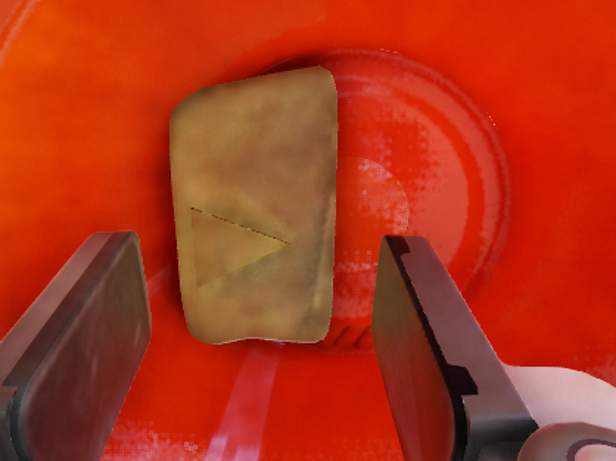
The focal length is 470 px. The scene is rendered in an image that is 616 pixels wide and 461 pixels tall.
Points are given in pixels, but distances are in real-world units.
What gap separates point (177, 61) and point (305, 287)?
0.193 feet

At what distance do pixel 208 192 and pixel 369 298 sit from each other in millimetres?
51

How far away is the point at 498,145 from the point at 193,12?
0.238 ft

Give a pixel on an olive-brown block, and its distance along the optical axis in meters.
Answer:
(235, 150), 0.098 meters

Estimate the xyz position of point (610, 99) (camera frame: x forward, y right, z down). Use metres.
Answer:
(0.080, 0.050, -0.022)

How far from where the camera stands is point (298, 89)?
0.315 feet

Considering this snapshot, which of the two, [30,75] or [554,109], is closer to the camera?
[30,75]

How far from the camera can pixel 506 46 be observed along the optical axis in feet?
0.277

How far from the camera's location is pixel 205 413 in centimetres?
10.6

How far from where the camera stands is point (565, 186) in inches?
3.88

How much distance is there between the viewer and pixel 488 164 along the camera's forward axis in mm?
110

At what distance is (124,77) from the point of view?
0.245ft

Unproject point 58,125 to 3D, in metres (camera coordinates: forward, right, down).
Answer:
(0.071, -0.039, -0.016)

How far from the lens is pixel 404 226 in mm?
115

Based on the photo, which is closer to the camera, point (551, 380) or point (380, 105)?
point (551, 380)

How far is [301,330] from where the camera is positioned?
118 mm

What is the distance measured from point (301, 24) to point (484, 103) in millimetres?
44

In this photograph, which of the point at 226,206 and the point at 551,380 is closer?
the point at 551,380
